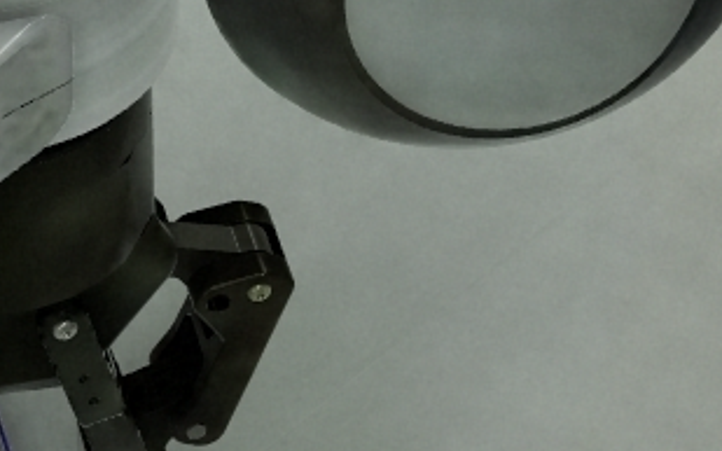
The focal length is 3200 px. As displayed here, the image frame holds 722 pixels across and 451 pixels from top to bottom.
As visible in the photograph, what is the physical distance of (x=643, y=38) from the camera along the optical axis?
1.818 feet

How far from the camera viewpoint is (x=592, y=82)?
0.557 m

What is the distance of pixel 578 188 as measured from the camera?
0.941m

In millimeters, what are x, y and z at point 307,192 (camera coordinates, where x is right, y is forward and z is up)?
(-16, 935, 10)

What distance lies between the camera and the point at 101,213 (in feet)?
2.293

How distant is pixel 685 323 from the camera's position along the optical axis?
905 mm

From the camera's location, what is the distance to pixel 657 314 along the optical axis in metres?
0.907

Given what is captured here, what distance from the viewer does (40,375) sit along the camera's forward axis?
2.491ft

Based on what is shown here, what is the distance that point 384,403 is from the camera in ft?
2.884

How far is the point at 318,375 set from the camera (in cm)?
88.5
